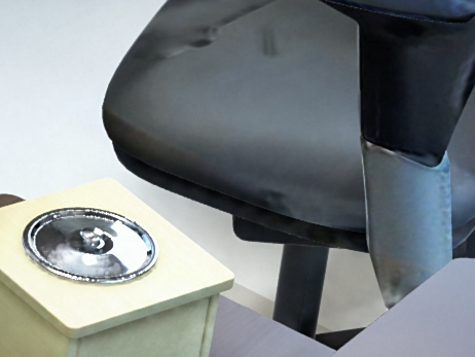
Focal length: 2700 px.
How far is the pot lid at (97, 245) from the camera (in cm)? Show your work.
Actual size ≈ 9.7 cm
Edges: (22, 233), (158, 256)
Apparent size = √((158 − 22)² + (256 − 233)²) = 138 px
Depth = focal length × actual size / apparent size = 2700 × 9.7 / 138 = 189.8 cm
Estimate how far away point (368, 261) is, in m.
3.543
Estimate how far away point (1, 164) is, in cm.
362.9
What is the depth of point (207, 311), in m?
1.926
